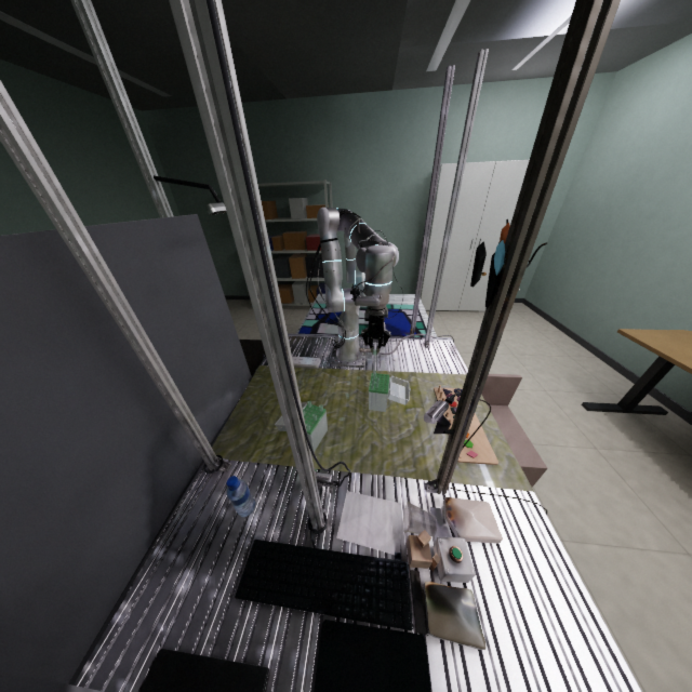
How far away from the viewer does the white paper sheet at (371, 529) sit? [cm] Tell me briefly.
Its depth is about 70.4 cm.
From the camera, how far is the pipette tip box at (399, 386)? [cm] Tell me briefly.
111.9 cm.
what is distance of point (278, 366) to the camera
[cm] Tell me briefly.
36.3 cm from the camera.
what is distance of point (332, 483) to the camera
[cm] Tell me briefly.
Somewhere near 64.6 cm.
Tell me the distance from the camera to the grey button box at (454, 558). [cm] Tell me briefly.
Depth: 58.2 cm.
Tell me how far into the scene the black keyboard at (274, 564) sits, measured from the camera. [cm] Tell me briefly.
The black keyboard at (274, 564) sits about 62.5 cm away.
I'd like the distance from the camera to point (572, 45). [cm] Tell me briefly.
The camera is 27.7 cm from point (572, 45).
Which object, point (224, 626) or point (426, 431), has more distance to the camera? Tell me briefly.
Probably point (426, 431).
